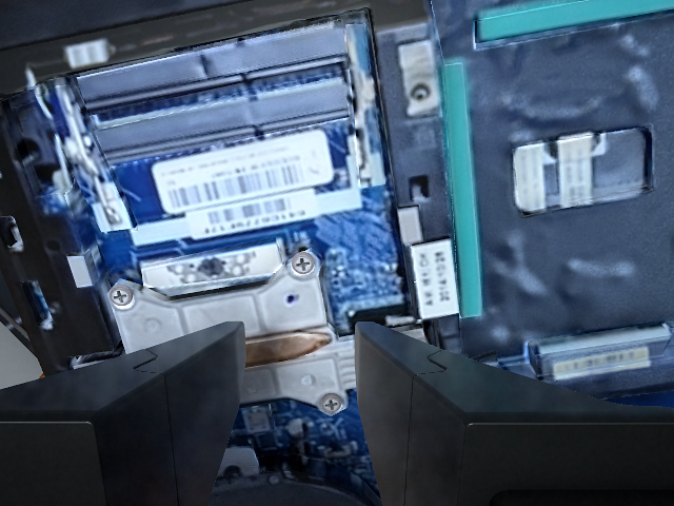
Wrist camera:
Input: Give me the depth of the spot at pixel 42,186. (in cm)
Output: Roughly 16.2 cm.
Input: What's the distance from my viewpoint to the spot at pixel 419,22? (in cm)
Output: That's 14.3 cm.
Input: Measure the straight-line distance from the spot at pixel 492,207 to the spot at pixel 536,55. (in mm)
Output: I'd say 40 mm.
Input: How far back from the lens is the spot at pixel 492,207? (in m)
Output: Its depth is about 0.170 m.
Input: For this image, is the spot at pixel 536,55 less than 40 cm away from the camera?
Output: Yes
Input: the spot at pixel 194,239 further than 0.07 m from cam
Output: Yes
